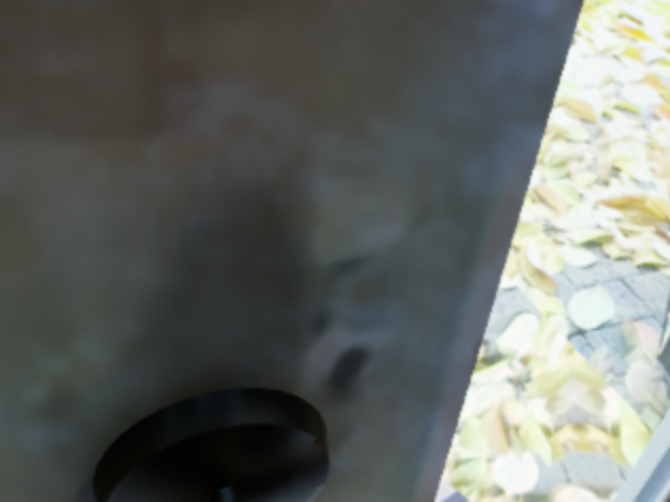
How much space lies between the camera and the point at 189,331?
0.167 metres

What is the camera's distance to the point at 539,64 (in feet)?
0.499

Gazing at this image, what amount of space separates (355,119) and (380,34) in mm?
17

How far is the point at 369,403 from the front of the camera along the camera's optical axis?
21.0 centimetres

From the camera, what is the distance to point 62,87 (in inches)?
4.74

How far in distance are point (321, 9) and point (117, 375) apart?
0.305 ft

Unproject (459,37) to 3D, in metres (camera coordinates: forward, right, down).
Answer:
(0.141, 0.022, -0.039)

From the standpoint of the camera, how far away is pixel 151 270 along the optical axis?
15.2 cm

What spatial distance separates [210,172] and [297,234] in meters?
0.026

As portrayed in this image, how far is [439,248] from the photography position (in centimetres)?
17.8

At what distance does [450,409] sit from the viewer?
0.227 metres

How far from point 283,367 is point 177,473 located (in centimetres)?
3.7

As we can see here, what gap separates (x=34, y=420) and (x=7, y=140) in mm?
75

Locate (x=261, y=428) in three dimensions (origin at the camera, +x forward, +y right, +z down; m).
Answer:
(0.184, -0.018, 0.044)

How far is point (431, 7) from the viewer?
135 millimetres

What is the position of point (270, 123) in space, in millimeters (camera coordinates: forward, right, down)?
(139, -12, -23)

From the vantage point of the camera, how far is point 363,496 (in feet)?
0.804

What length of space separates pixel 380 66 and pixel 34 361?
0.308ft
